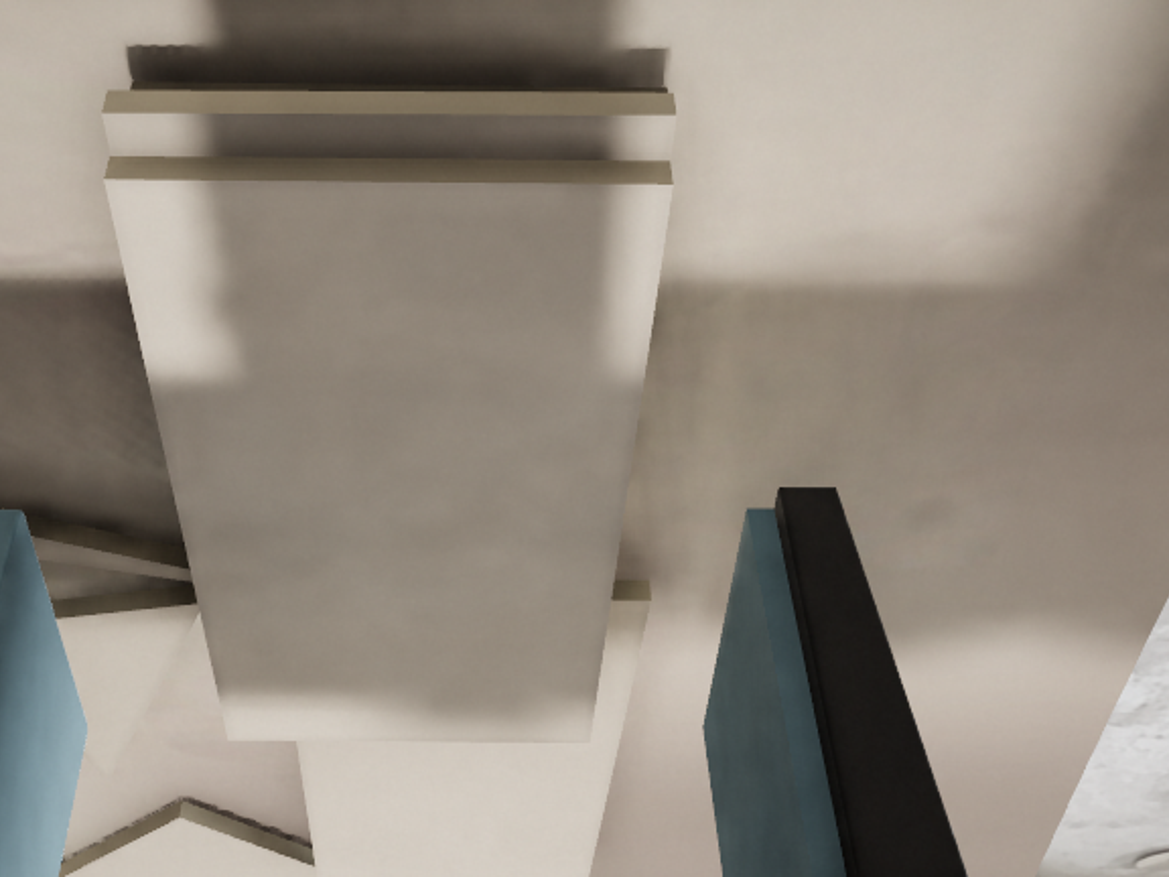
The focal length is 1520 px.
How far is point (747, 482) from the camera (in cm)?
14.0
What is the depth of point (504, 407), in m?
0.112
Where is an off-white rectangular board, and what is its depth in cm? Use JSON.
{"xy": [149, 128], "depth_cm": 9.6}
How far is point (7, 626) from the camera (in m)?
0.107
